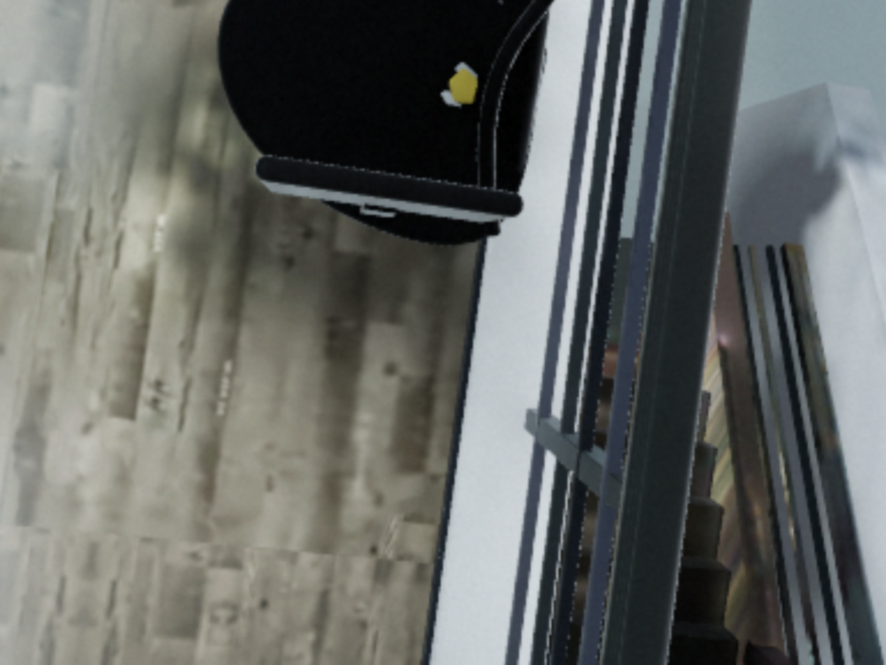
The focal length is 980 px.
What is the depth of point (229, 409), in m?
2.32
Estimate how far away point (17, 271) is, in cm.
225.1
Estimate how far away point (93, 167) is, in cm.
227.6
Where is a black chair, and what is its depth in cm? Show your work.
Position in the image: (370, 79)
Opposite edges: (221, 18), (542, 74)
Apparent span = √((542 - 221)² + (74 - 18)²) = 326 px
True span ≈ 62.5 cm
Distance = focal length · true span / apparent span = 980 · 62.5 / 326 = 187.9 cm
